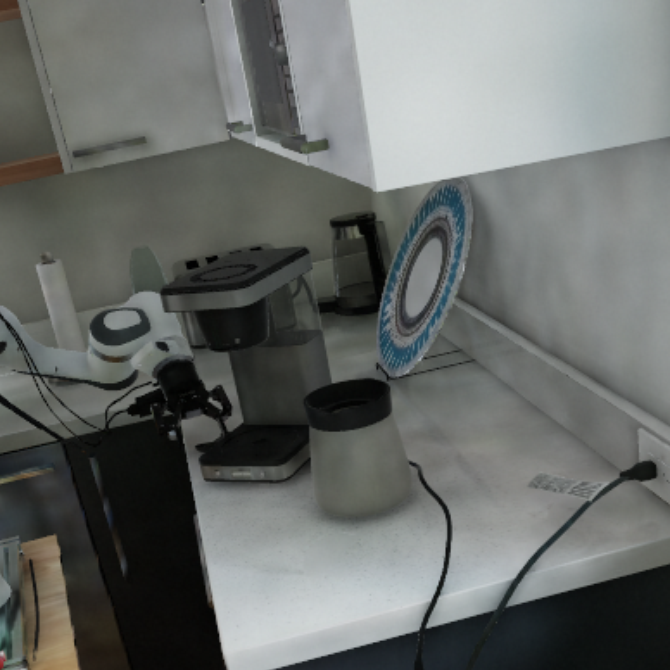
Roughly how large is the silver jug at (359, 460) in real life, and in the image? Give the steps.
Real size ≈ 22.1 cm
Endpoints: (349, 380), (366, 516)
Size in the image = √((366 - 349)² + (516 - 380)²) = 137 px
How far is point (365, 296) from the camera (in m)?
2.587
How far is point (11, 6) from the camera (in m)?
2.217
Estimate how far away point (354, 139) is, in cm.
109.7
